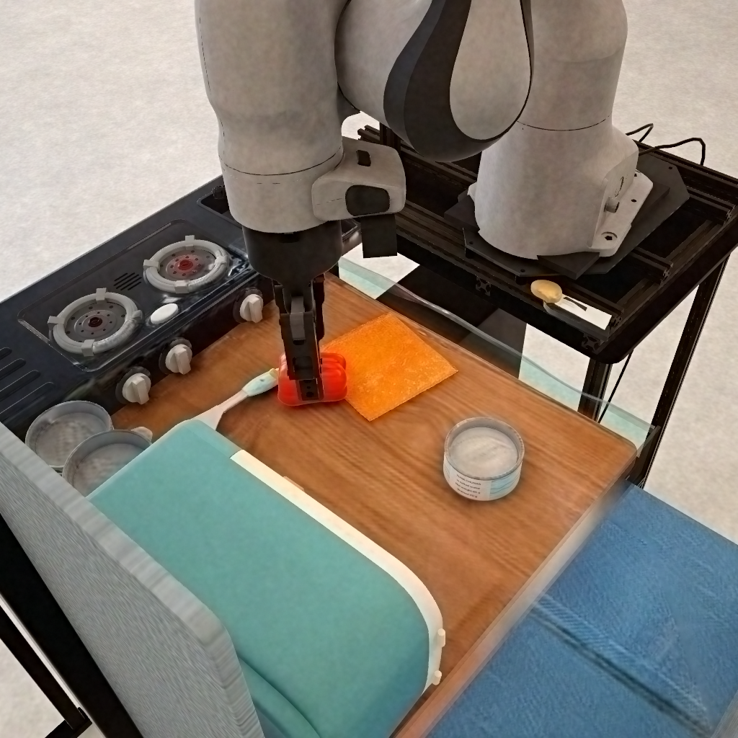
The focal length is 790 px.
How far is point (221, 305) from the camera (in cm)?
78.1
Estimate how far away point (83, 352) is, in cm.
72.6
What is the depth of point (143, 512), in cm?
47.0
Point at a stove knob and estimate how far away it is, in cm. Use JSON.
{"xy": [181, 360], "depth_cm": 74.9}
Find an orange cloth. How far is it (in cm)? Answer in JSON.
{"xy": [393, 354], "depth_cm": 77.4}
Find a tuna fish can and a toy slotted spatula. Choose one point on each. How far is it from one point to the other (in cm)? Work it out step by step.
Tuna fish can: pixel (481, 449), depth ≈ 66.1 cm
Toy slotted spatula: pixel (212, 421), depth ≈ 70.9 cm
Gap in the image plane ≈ 23.4 cm
Depth gap = 70.9 - 66.1 = 4.8 cm
Distance = √(gap in the image plane² + depth gap²) = √(23.4² + 4.8²) = 23.9 cm
